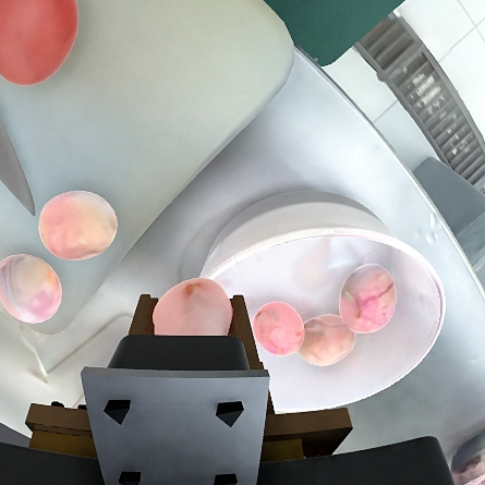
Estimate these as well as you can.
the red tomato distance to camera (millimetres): 116
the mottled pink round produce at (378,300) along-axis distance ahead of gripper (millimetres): 68
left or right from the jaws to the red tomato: left
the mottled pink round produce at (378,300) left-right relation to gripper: right
